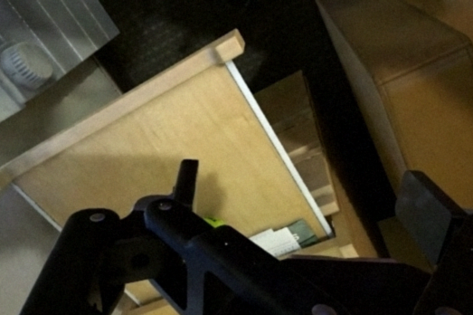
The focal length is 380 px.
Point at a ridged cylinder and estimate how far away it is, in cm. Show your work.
Pixel: (34, 70)
Opposite edges: (9, 78), (43, 50)
Apparent span = √((43 - 9)² + (78 - 50)²) = 44 px
Real span ≈ 6.5 cm
Distance from the camera = focal length · real span / apparent span = 380 · 6.5 / 44 = 56.1 cm
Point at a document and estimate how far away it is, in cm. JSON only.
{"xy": [301, 231], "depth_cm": 52.1}
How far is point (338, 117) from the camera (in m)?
1.185
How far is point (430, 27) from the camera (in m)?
0.441
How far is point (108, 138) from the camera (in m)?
0.459
